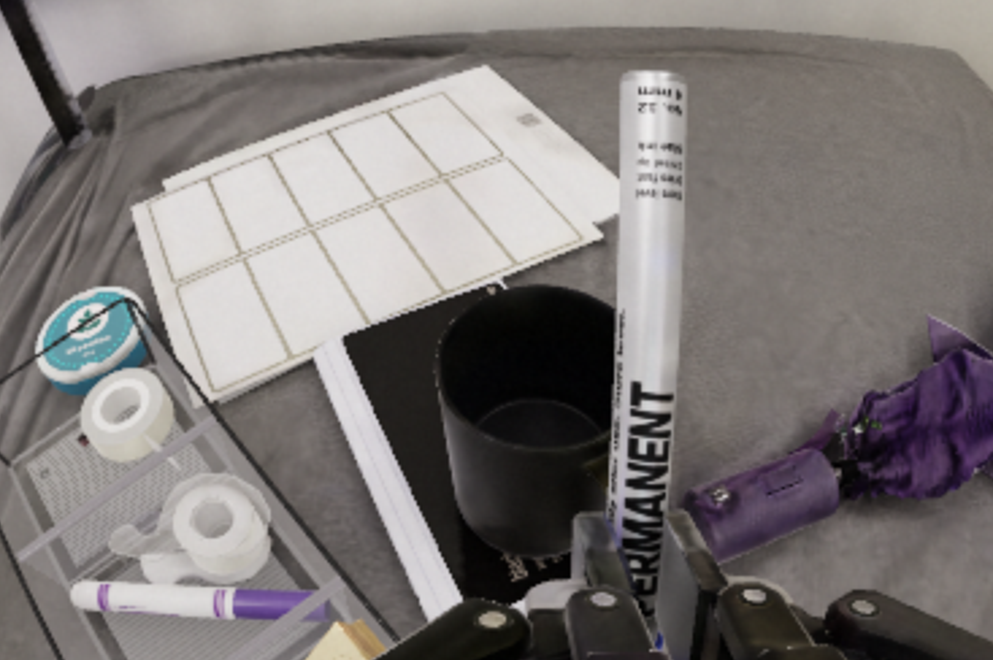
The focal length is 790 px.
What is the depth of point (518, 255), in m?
0.49
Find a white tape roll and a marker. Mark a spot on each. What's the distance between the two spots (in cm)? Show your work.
White tape roll: pixel (206, 528), depth ≈ 37.1 cm
Marker: pixel (642, 163), depth ≈ 13.7 cm
Gap in the image plane ≈ 18.5 cm
Depth gap = 37.1 - 13.7 = 23.4 cm
Distance = sqrt(gap in the image plane^2 + depth gap^2) = sqrt(18.5^2 + 23.4^2) = 29.8 cm
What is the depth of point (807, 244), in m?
0.50
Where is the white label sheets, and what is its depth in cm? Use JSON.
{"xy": [374, 206], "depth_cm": 52.3}
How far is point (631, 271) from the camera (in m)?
0.14
